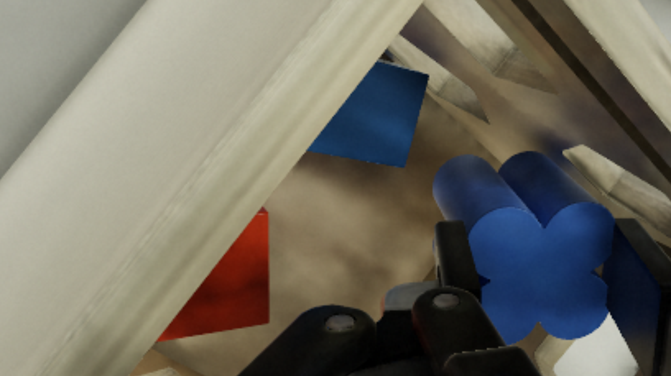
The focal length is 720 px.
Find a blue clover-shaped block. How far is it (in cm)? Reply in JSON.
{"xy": [555, 235], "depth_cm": 16.4}
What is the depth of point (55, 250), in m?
0.116
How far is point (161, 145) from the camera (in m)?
0.108
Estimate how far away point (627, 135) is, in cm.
13.9
